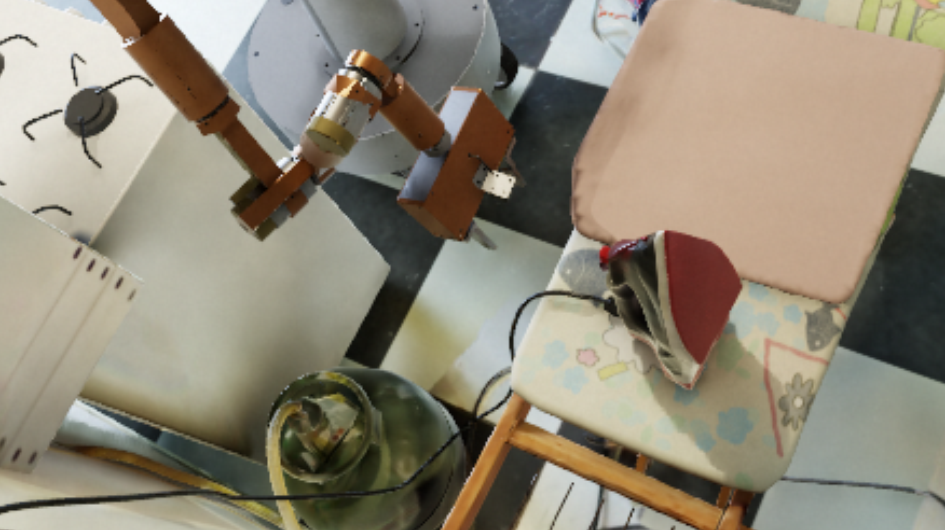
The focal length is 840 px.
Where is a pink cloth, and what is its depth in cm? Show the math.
Location: (779, 175)
Opposite edges: (604, 100), (901, 180)
Apparent size = √((901 − 604)² + (180 − 100)²) = 308 px
Real size ≈ 36.9 cm
Distance = focal length × real size ÷ apparent size = 840 × 36.9 ÷ 308 = 100.6 cm
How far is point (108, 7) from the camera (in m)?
0.951
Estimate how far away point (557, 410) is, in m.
0.980
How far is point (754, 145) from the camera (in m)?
1.029
